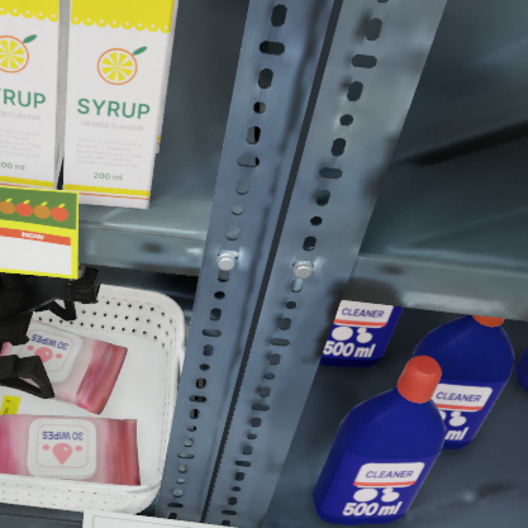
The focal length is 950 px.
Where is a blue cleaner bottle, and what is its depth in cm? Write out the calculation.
Pixel: (360, 488)
Edge pixels: (343, 420), (430, 468)
Span in the image = sqrt((430 - 343)**2 + (468 - 420)**2) = 99 px
True span ~ 9.6 cm
Distance = focal length * true span / span in the image = 950 * 9.6 / 99 = 92.1 cm
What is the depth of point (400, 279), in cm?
64.9
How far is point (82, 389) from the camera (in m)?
0.993
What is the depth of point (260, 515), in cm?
87.0
